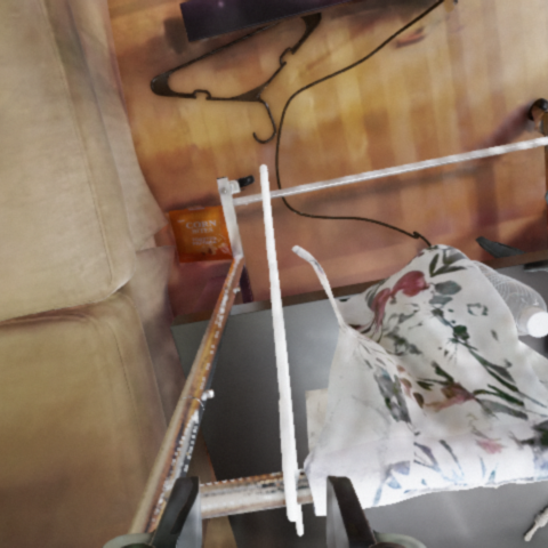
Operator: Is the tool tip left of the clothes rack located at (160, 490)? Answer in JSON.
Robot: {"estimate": false}
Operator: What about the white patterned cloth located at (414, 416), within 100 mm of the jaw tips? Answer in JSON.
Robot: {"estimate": false}
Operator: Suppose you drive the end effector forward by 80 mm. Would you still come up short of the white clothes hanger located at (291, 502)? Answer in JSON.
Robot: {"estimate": true}
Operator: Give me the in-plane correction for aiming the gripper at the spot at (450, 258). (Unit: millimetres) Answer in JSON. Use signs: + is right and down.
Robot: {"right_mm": 197, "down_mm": -85}
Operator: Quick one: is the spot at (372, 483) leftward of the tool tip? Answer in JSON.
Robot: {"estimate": false}
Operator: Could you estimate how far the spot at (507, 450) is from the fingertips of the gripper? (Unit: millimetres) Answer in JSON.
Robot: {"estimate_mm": 200}
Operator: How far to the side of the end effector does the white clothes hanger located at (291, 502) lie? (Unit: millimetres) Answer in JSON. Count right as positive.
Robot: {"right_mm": 17}
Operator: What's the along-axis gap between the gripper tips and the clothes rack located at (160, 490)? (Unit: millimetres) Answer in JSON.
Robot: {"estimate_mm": 155}
